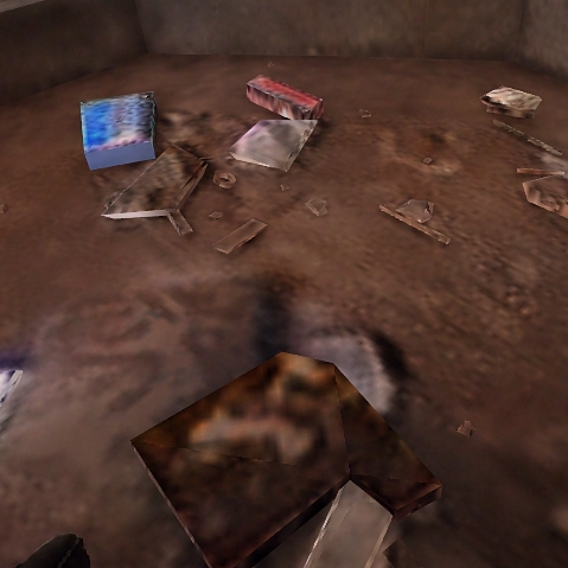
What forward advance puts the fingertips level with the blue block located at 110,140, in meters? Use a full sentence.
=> Along the gripper's pointing direction, the blue block located at 110,140 lies ahead of the fingertips by 0.148 m.
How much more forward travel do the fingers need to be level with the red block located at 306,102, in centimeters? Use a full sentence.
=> Only counting the approach direction, the red block located at 306,102 is forward of the fingertip plane by 17.5 cm.
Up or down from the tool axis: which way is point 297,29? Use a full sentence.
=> In gripper coordinates, pointing straight at point 297,29 requires the gripper to move up.
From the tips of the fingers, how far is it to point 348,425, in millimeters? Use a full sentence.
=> Point 348,425 is located 46 mm from the end effector's fingertips.
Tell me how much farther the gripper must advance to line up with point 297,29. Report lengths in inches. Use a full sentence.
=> The remaining forward travel before the fingers are even with point 297,29 is 9.0 in.
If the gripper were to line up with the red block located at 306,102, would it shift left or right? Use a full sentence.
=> The red block located at 306,102 lies to the gripper's left.
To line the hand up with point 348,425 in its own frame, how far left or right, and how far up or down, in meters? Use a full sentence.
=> To center point 348,425 on the tool axis, the gripper moves 0.004 m to the left and 0.012 m down.
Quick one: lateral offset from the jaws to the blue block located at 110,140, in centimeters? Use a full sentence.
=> For the fingers to line up with the blue block located at 110,140, the hand should shift 8.6 cm to the left.
